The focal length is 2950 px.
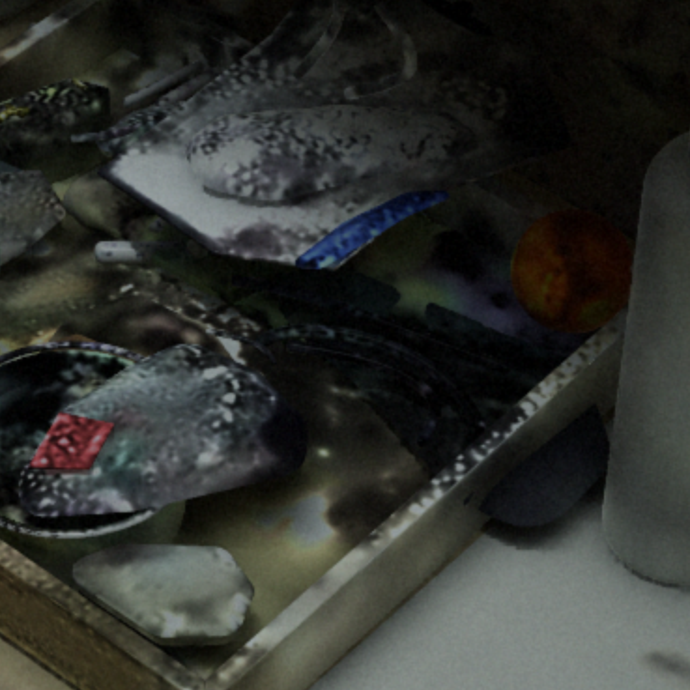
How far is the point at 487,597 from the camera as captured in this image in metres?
0.928

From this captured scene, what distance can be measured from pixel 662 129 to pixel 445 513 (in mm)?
190

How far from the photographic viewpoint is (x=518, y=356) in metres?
0.984

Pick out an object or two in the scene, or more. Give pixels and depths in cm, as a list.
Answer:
- round tub [17,431]: 93.3 cm
- orange ball [563,290]: 97.5 cm

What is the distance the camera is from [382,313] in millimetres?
998

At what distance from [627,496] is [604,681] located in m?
0.058

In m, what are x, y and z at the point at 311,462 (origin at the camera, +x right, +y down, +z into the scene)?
(-0.011, 0.038, 0.956)

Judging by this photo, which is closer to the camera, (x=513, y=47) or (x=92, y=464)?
(x=92, y=464)

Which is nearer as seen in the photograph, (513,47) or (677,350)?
(677,350)

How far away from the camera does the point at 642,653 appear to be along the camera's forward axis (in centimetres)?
91.3

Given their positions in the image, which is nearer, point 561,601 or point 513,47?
point 561,601

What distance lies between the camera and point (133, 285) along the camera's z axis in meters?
1.012

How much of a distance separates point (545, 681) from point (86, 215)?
0.243 meters

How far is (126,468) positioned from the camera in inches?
35.52

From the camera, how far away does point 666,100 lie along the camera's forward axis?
102.4 centimetres

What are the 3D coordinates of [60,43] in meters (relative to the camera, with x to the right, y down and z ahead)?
(-0.103, -0.109, 1.070)

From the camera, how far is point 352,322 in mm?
991

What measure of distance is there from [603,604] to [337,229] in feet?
0.496
